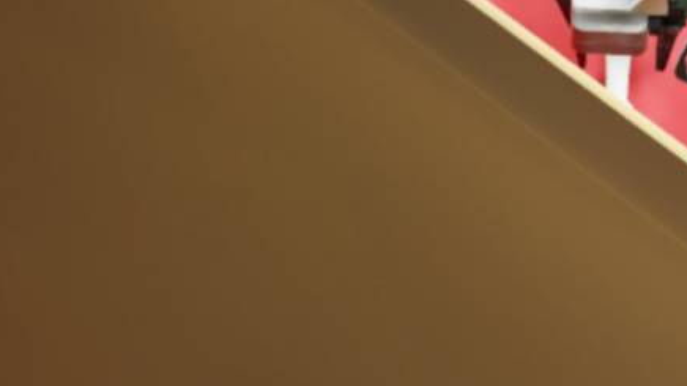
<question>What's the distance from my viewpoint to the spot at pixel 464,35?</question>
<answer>Around 4.7 feet.</answer>
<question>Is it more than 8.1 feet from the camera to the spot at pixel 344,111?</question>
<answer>No.</answer>
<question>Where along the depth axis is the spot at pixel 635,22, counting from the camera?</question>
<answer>The depth is 7.5 feet.</answer>
